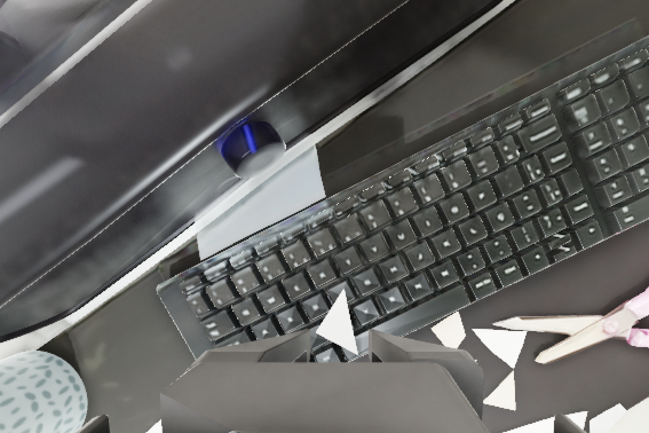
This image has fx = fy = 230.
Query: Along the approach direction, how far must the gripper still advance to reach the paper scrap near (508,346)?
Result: Something like 24 millimeters.
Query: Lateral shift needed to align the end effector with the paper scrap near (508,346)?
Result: Probably 119 millimeters to the right.
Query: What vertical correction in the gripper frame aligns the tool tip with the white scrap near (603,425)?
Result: Go 75 millimeters down.
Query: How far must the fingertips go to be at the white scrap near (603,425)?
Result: I estimate 203 millimeters.
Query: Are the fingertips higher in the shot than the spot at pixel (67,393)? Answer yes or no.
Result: Yes.
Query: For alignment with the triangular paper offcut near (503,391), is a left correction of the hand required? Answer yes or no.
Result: No
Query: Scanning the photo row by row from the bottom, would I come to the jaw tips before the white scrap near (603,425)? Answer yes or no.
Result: No.
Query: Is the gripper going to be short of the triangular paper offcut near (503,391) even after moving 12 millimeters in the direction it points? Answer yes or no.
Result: Yes
